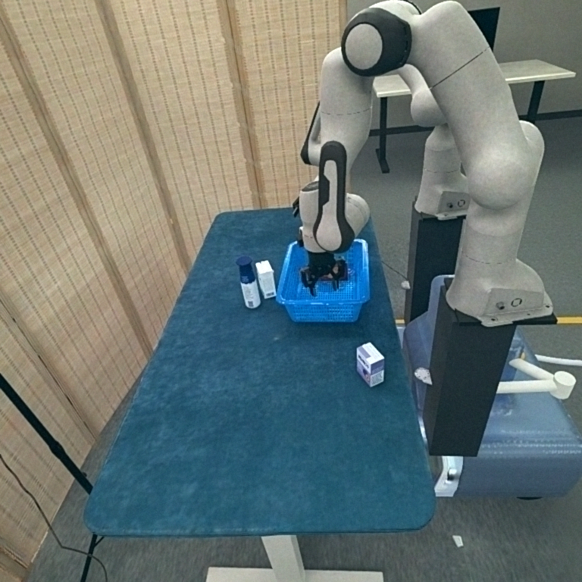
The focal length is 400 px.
Measured from the camera, the surface at (x=407, y=34) is 66.4 cm away.
The segment joining the surface at (x=330, y=261) and the white bottle at (x=252, y=300) has a length of 30.3 cm.
The camera sees the white milk carton at (x=265, y=288) at a depth of 131.2 cm.
From the white milk carton at (x=265, y=288) to the surface at (x=461, y=411) it is 67.9 cm.
The vector from the surface at (x=467, y=265) to the surface at (x=482, y=159) has a length of 25.8 cm.
As the crow flies, the surface at (x=407, y=34) to the surface at (x=474, y=83) is 13.8 cm.
